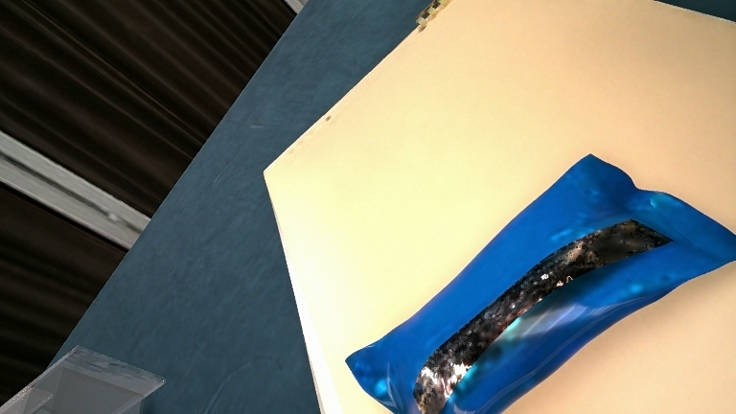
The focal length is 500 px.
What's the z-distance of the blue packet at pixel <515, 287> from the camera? 6.1 inches
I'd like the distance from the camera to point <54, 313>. 26.2 inches
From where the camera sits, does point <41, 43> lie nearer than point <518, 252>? no
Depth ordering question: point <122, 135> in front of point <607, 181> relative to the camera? no
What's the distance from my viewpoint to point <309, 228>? 11.2 inches
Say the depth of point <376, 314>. 8.6 inches
